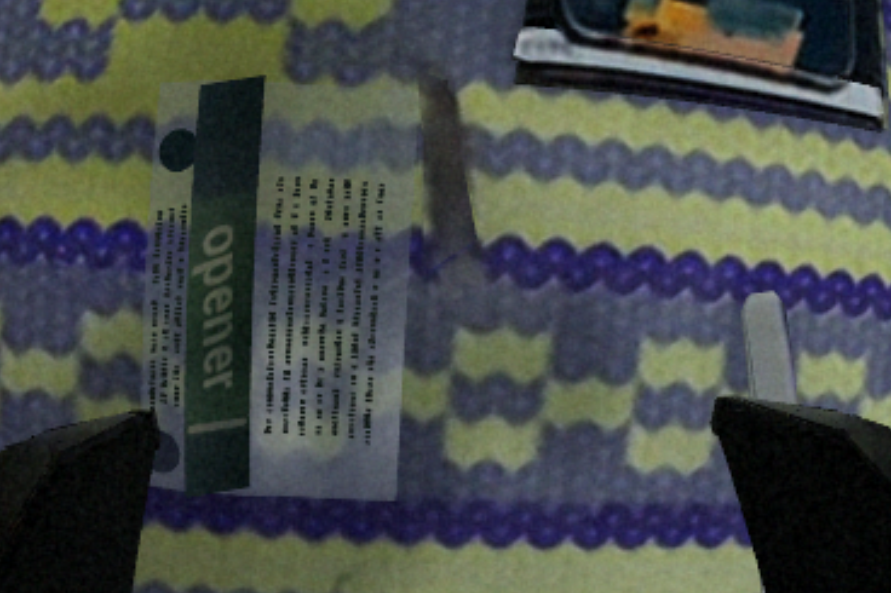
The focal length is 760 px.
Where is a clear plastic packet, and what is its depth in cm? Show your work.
Location: (284, 214)
Edges: (264, 495), (288, 82)
Apparent span = sqrt((288 - 264)^2 + (495 - 82)^2) = 414 px
Actual span ≈ 8.6 cm
Depth = focal length * actual span / apparent span = 760 * 8.6 / 414 = 15.8 cm
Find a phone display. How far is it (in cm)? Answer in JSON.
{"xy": [860, 105], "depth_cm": 15.1}
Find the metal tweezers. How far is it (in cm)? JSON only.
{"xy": [775, 349], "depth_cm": 15.9}
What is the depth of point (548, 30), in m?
0.145
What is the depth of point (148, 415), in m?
0.098
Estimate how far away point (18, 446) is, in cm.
7.2
